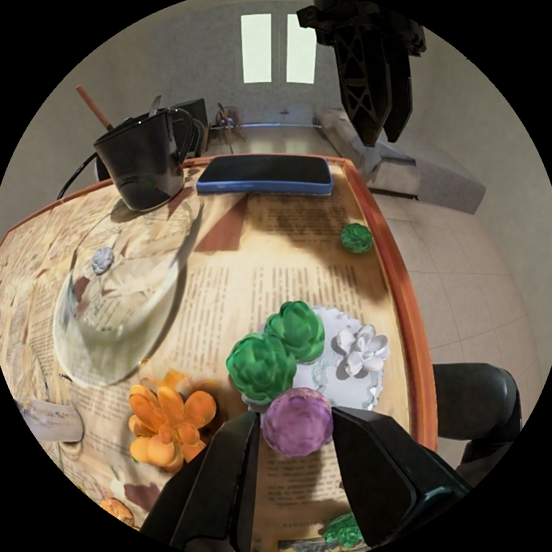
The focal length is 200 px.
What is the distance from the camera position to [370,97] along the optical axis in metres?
0.063

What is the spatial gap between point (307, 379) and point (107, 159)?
22.6 centimetres

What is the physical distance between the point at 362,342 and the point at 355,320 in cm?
2.1

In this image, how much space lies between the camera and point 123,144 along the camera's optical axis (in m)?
0.107

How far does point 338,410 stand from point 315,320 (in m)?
0.039

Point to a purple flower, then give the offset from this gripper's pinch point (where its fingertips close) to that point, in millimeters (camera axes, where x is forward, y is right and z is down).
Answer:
[307,420], offset (-7, 2, -4)

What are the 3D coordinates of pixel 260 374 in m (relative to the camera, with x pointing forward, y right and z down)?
(0.065, -0.006, 0.035)

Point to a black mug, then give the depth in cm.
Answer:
[156,176], 15.0 cm

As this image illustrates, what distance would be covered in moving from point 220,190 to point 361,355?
18.2 centimetres

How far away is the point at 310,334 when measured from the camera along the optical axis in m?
0.077

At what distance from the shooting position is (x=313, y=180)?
174 millimetres

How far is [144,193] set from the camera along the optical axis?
154 millimetres

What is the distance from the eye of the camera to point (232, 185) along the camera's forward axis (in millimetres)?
175

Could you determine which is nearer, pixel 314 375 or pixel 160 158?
pixel 314 375

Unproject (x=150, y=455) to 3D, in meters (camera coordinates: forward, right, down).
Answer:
(0.052, -0.058, 0.083)

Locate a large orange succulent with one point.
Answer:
(164,438)

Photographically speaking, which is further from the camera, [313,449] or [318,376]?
[318,376]

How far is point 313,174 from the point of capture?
180mm

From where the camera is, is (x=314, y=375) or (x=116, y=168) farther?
(x=116, y=168)

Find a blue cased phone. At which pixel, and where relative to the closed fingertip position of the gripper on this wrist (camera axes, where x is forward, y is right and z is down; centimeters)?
(313, 171), offset (12.3, 3.0, -15.9)

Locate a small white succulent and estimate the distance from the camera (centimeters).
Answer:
[365,346], 7.8 centimeters

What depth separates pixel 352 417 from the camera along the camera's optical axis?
43mm

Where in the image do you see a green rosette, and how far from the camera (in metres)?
(361, 234), 0.135 metres
